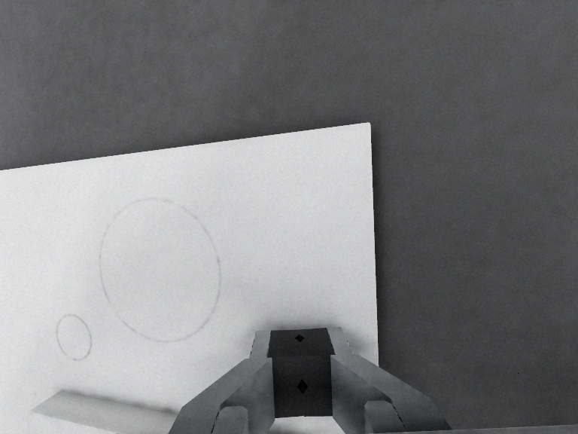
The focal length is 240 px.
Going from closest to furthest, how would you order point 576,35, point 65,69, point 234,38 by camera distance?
1. point 576,35
2. point 234,38
3. point 65,69

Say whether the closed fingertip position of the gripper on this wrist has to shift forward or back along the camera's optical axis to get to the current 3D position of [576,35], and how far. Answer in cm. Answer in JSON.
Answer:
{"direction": "back", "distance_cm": 1.8}

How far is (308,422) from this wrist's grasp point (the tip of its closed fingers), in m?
0.031

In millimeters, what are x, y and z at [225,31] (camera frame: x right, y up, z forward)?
(-25, 73, 94)

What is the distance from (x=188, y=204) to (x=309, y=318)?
0.064m

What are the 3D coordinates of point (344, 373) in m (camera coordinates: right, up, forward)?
(0.014, -0.040, 0.061)

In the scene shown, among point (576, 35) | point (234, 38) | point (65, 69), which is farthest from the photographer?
point (65, 69)

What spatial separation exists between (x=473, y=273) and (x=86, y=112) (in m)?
0.174

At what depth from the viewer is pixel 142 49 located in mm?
104

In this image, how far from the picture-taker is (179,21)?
9.9cm

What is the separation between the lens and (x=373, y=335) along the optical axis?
0.265 feet

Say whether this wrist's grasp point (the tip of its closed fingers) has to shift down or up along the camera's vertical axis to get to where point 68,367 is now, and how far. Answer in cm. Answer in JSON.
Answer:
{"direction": "down", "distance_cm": 2.9}

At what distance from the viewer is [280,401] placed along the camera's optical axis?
6.7 cm

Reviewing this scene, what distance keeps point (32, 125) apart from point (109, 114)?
0.051 meters

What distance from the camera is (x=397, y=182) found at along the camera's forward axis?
0.082m

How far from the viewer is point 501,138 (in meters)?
0.074

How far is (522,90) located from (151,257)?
14.3 cm

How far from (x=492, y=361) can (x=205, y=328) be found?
0.336ft

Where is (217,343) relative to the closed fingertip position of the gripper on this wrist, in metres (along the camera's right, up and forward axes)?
(-0.032, -0.005, 0.011)

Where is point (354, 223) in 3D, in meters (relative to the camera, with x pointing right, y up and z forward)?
(0.022, -0.002, 0.080)

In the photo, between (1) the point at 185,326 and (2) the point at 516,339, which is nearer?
(2) the point at 516,339

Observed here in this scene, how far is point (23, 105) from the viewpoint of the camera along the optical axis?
0.406ft

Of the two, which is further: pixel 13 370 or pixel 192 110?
pixel 13 370

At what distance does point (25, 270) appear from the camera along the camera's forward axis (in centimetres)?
12.2

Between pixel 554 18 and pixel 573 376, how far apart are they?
0.348 ft

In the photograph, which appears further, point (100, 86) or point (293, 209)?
point (100, 86)

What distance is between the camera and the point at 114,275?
108 millimetres
